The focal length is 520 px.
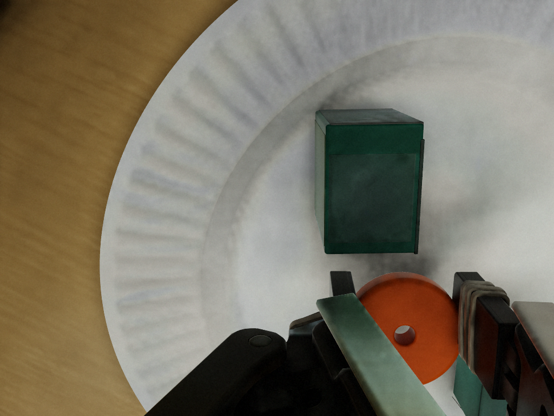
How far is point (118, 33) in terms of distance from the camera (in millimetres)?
172

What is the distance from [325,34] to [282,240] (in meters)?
0.073

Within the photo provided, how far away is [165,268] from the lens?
178 mm

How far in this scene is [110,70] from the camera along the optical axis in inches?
6.90

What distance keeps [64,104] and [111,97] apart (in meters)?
0.016

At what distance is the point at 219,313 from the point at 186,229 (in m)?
0.039

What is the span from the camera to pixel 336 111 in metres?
0.170

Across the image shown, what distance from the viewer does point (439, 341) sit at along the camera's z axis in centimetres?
16.4

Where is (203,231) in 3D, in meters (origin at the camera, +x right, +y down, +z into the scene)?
(-0.025, 0.008, 0.177)

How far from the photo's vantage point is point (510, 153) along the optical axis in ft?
0.596

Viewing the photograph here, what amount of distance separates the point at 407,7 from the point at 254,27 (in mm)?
46

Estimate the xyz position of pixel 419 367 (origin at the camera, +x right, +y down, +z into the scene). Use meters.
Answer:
(0.045, 0.051, 0.166)

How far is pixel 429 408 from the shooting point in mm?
83

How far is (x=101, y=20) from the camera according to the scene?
0.561 feet

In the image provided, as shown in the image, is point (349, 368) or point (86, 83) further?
point (86, 83)

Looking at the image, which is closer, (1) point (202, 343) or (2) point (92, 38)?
(2) point (92, 38)

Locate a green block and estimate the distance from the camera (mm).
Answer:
(374,190), 143 mm

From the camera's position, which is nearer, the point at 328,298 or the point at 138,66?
the point at 328,298
